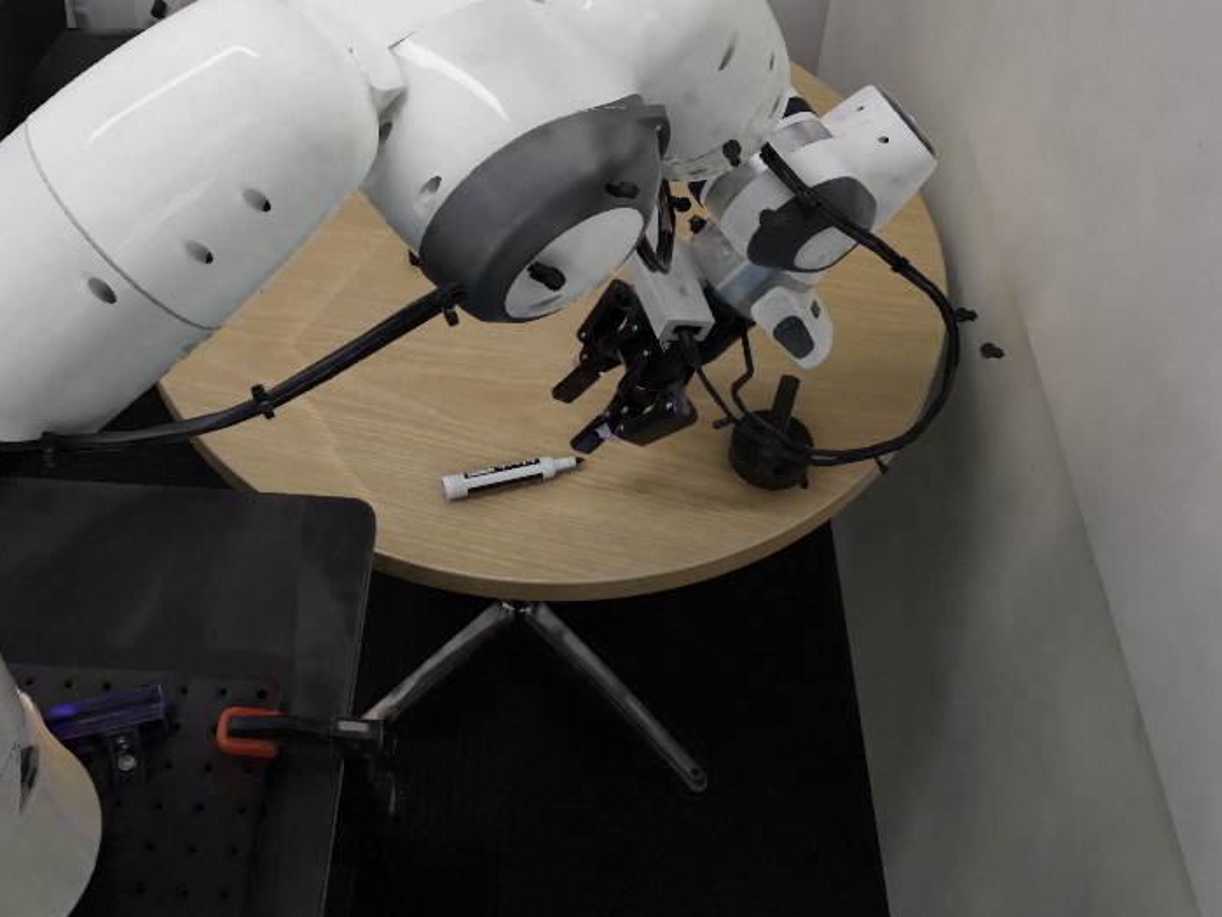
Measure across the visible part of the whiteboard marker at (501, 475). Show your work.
Physical size ≈ 12.2 cm
Edges: (441, 489), (584, 457)
Apparent size = √((584 - 441)² + (489 - 457)²) = 147 px
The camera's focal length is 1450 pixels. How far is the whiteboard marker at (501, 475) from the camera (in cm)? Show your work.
Depth = focal length · physical size / apparent size = 1450 · 12.2 / 147 = 120.3 cm
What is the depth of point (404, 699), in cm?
174.1
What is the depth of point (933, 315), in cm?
133.4
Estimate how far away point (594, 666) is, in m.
1.77
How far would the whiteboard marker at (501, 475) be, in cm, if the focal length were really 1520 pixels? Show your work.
Depth = focal length · physical size / apparent size = 1520 · 12.2 / 147 = 126.1 cm
